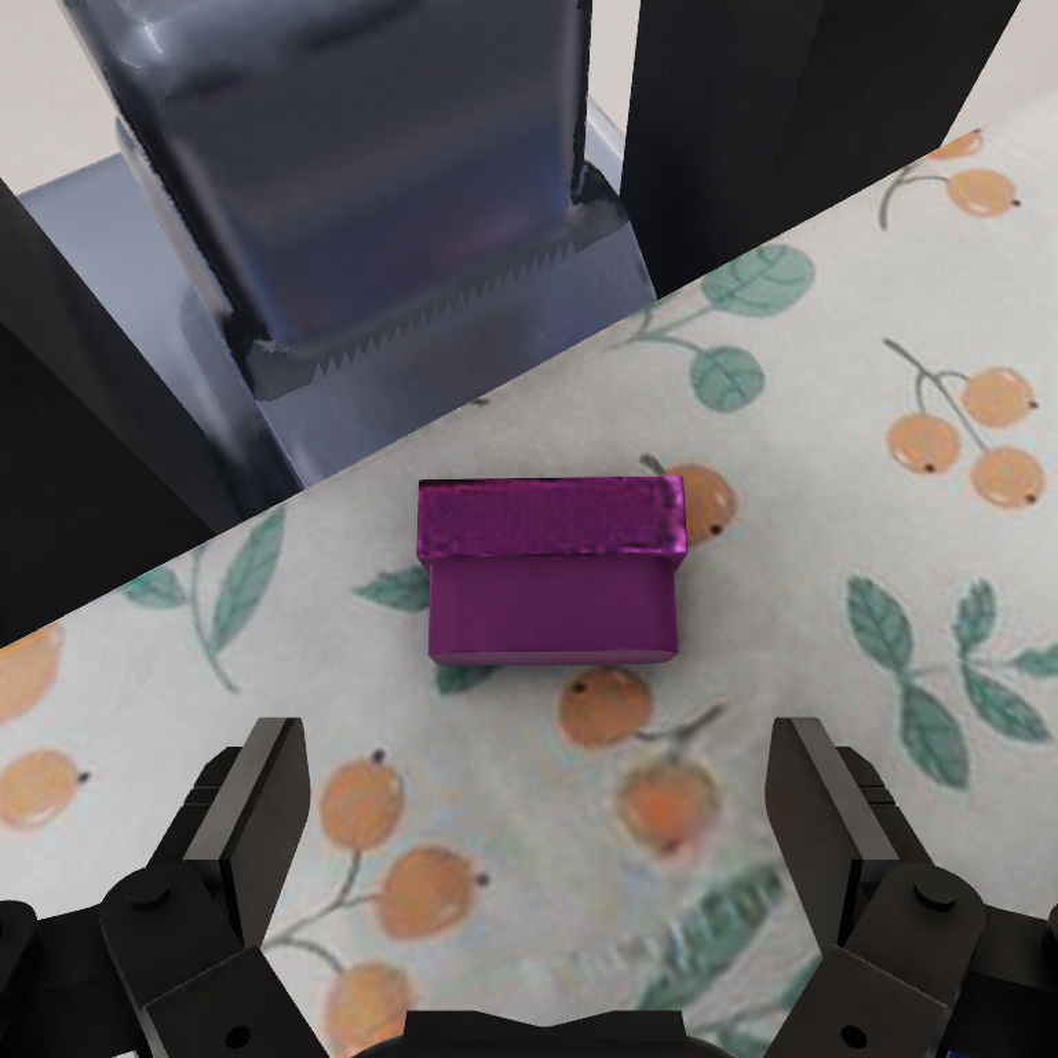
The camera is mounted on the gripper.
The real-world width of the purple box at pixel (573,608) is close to 5.9 centimetres.
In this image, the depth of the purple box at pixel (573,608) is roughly 18.8 centimetres.
